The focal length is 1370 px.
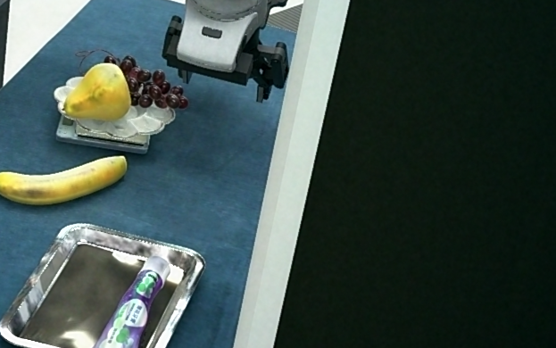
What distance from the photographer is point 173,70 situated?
81.54 inches

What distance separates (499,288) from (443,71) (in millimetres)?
280

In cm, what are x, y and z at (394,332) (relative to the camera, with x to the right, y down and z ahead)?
(8.7, 11.8, 103.0)

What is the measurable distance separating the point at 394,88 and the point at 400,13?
56 mm

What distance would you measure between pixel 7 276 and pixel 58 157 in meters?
0.28

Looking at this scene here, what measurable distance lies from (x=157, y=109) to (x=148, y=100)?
2.4cm

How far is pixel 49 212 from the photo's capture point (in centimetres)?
168.6

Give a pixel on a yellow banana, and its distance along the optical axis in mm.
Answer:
[36, 190], 1678 mm

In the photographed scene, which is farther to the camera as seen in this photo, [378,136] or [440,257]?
[440,257]

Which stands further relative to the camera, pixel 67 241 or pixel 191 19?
pixel 67 241

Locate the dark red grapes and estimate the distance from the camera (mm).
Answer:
[149,92], 1864 mm

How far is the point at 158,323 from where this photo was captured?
153.2 centimetres

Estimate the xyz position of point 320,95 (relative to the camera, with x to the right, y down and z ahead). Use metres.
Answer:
(0.025, -0.047, 0.809)

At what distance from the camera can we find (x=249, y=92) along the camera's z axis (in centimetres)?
205.4

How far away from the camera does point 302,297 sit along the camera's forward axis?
2.999 feet

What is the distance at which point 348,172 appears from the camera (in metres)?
0.88

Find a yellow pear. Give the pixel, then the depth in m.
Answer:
[99, 102], 1.789 m

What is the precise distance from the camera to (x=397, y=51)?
0.85m

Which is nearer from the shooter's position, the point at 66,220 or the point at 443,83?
the point at 443,83

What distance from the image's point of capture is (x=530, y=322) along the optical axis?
3.923 ft
